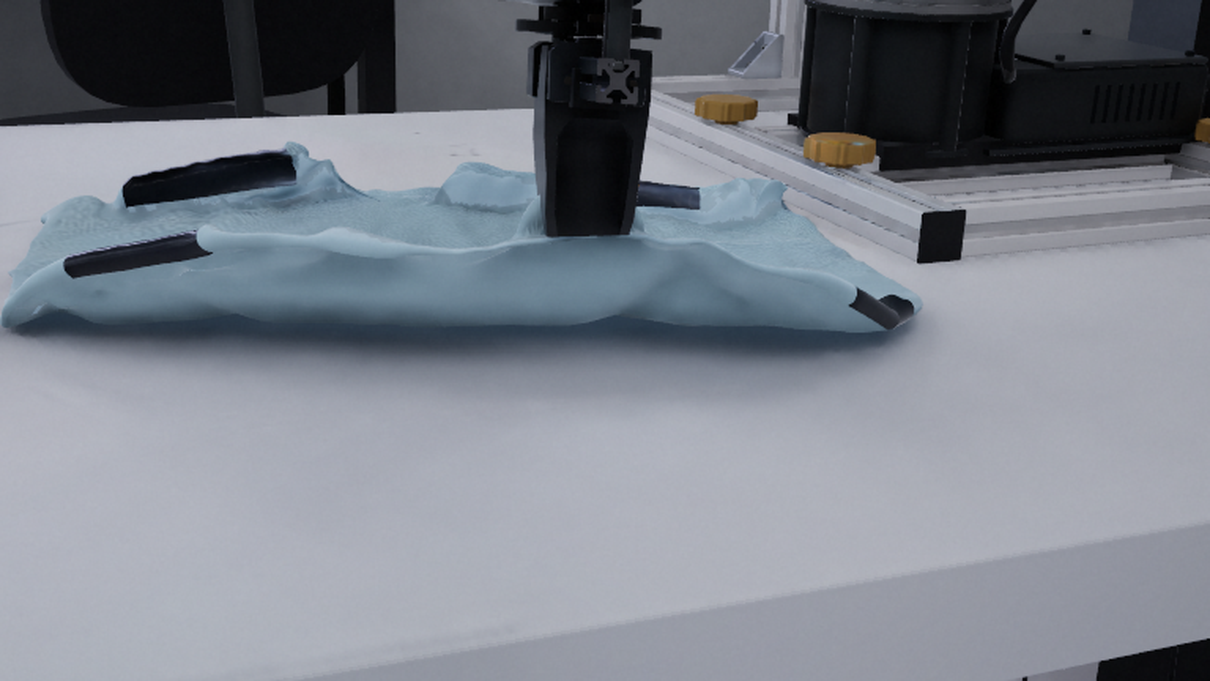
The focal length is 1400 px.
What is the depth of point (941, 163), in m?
0.641
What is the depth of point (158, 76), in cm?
172.7
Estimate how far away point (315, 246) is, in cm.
37.7
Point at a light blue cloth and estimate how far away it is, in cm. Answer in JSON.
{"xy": [378, 245], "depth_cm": 37.4}
